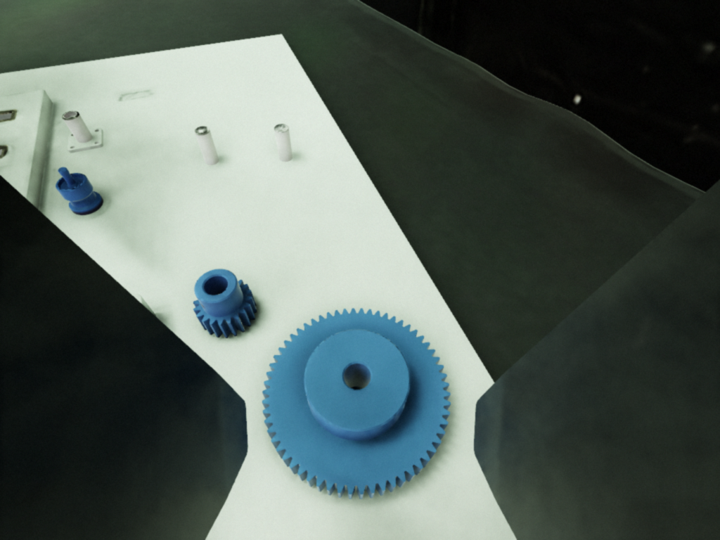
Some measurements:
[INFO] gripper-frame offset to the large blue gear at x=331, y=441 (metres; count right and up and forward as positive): [-0.009, -0.026, +0.035]
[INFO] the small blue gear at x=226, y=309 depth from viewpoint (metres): 0.143
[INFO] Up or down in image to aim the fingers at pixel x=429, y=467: down
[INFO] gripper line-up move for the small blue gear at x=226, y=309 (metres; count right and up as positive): [-0.049, +0.008]
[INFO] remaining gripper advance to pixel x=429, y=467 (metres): 0.038
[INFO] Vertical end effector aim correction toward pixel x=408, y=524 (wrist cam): down
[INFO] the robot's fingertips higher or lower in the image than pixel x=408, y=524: higher
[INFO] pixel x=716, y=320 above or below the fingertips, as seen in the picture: above
